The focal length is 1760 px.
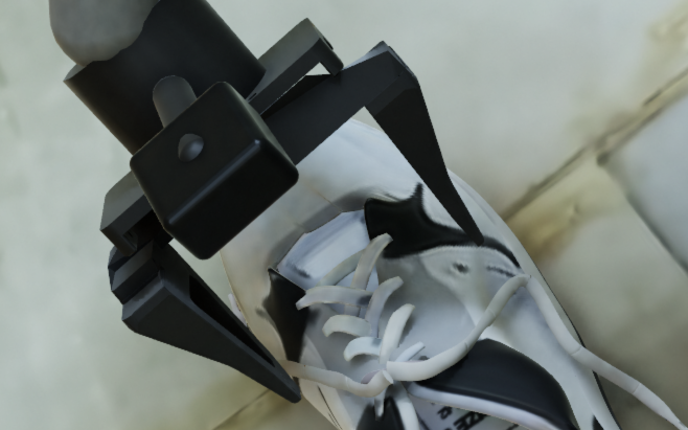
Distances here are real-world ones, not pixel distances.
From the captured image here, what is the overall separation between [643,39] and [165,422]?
0.890 ft

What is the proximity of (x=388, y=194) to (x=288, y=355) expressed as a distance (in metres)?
0.077

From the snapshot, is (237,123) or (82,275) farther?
(82,275)

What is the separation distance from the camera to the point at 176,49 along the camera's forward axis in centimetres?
60.4

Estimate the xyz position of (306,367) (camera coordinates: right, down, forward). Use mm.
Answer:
(-14, 60, 688)

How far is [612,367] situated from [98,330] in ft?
0.850

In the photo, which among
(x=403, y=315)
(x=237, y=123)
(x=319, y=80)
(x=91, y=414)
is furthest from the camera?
(x=91, y=414)

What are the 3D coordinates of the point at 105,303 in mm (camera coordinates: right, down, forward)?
(-113, 42, 831)

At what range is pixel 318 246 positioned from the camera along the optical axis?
2.339ft

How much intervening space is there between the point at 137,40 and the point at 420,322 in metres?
0.153

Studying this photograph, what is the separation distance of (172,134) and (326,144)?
0.192m

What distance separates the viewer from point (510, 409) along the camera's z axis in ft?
2.027

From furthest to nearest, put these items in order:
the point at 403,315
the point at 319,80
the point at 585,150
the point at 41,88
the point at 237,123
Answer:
the point at 41,88, the point at 585,150, the point at 403,315, the point at 319,80, the point at 237,123

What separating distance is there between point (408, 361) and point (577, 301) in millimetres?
129

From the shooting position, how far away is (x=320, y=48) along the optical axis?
23.75 inches

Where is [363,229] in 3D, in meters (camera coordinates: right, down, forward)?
(0.008, 0.006, 0.708)

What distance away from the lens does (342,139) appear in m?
0.744

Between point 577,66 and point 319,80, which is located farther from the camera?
point 577,66

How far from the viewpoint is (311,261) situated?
712 mm

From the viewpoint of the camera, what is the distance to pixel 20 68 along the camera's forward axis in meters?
0.909

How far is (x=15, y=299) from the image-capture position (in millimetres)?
854

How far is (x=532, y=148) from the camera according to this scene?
76.8 centimetres
